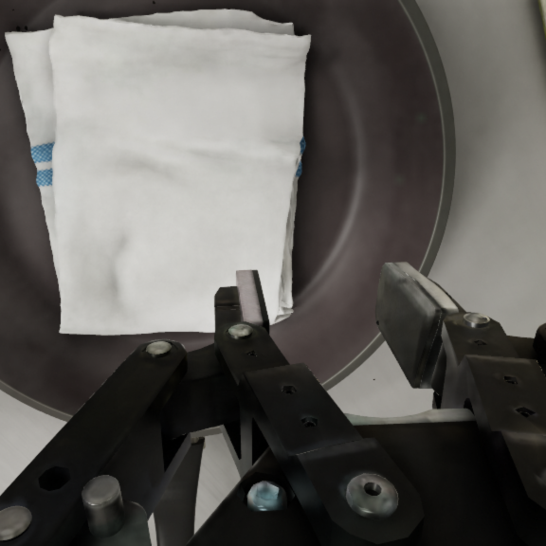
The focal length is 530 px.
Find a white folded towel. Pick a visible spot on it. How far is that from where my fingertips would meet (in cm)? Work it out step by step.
Where the fingertips would meet: at (315, 294), depth ≈ 16.7 cm
White folded towel: at (136, 230), depth ≈ 32.3 cm
Ahead = object depth - fingertip depth = 32.3 - 16.7 = 15.6 cm
Right of the fingertips ≈ -8.0 cm
Down from the fingertips ≈ -3.3 cm
Distance = sqrt(ahead^2 + right^2 + down^2) = sqrt(15.6^2 + (-8.0)^2 + (-3.3)^2) = 17.8 cm
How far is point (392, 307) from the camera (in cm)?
15.3
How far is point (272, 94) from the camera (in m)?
0.30
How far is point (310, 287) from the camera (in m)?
0.36
